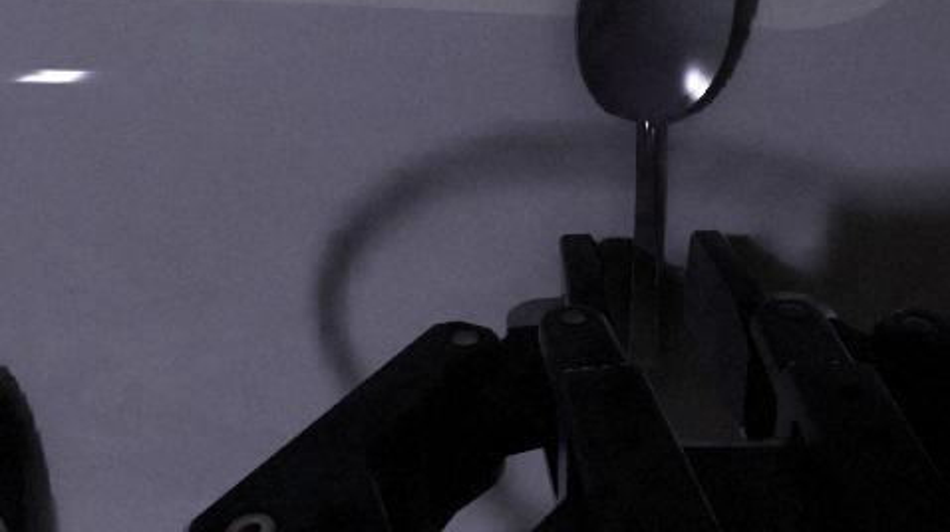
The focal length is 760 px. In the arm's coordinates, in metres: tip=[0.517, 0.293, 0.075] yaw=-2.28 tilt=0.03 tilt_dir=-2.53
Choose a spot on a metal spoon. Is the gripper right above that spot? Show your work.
Metal spoon: pixel (634, 32)
Where the gripper would land: (625, 247)
Offset right in the picture ~ 0.001 m
Offset up in the picture ~ 0.051 m
Picture right, in the arm's axes = (cos(yaw), sin(yaw)) = (cos(-2.28), sin(-2.28)) = (-0.651, -0.759)
Picture up, in the arm's axes = (-sin(yaw), cos(yaw)) = (0.759, -0.651)
Move = offset right * picture right + offset up * picture up = 0.001 * (-0.651, -0.759) + 0.051 * (0.759, -0.651) = (0.038, -0.034) m
New position = tip + move = (0.517, 0.293) + (0.038, -0.034) = (0.555, 0.259) m
Length of the move = sqrt(0.038**2 + (-0.034)**2) = 0.051 m
Lined up (within 0.02 m)? 0.051 >= 0.02, so no
